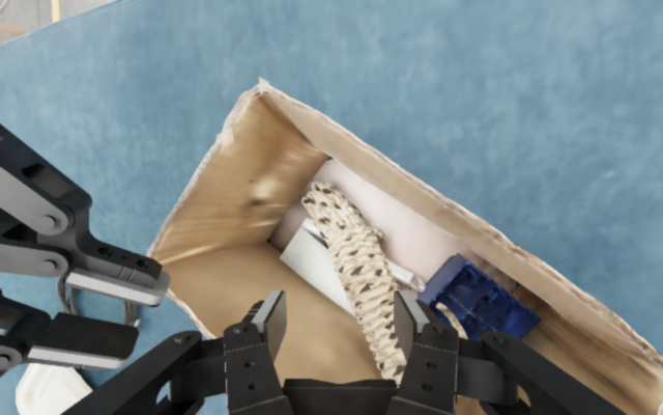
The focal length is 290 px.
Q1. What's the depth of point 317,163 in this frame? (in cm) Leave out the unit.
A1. 29.0

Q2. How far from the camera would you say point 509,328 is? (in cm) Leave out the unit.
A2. 22.8

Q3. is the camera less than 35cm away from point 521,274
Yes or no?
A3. Yes

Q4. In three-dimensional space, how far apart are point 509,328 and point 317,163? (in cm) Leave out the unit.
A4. 21.8

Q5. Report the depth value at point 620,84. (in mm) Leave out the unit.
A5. 245

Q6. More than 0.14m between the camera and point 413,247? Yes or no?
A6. Yes

